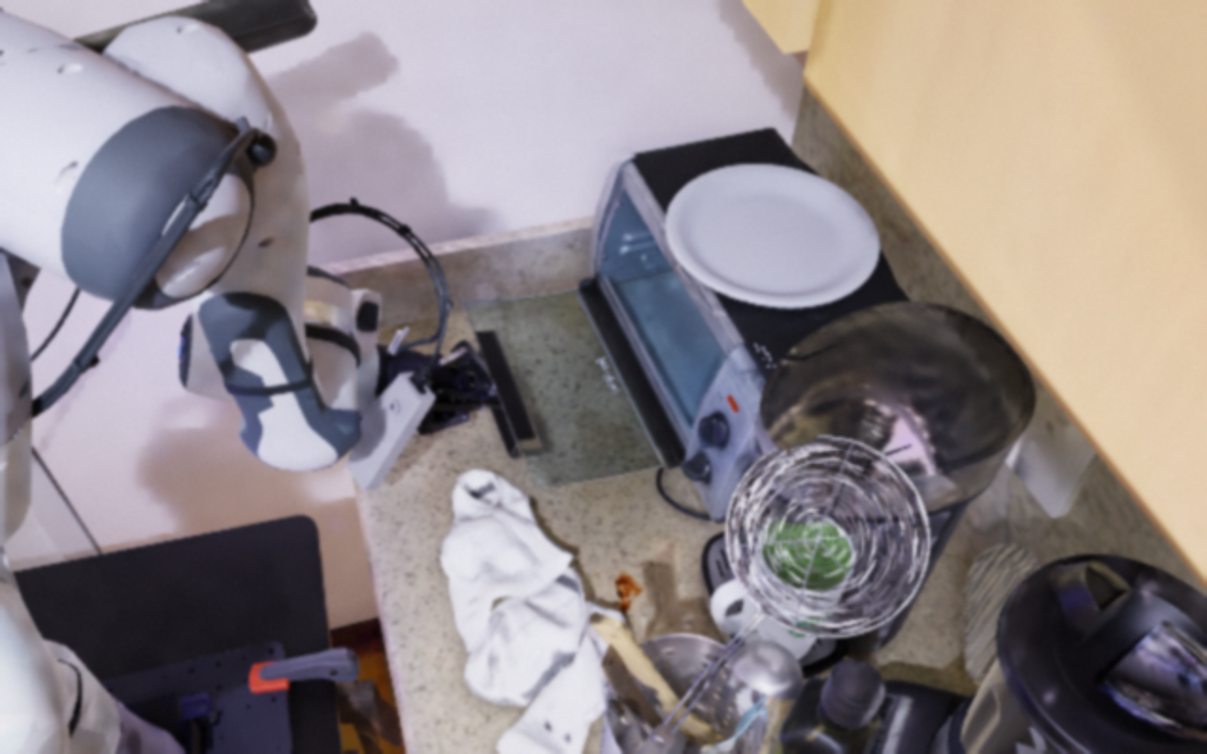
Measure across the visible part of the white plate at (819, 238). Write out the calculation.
Physical span ≈ 22.0 cm
Edge pixels: (666, 235), (878, 235)
Apparent span = 878 - 666 = 212 px
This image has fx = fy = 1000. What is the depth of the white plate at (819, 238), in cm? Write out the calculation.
Distance from the camera = focal length * physical span / apparent span = 1000 * 22.0 / 212 = 103.8 cm
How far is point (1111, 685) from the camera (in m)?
0.593
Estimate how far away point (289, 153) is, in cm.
63.3
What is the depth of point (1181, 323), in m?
0.354
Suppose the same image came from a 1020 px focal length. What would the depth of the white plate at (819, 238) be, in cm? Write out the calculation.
Distance from the camera = focal length * physical span / apparent span = 1020 * 22.0 / 212 = 105.8 cm
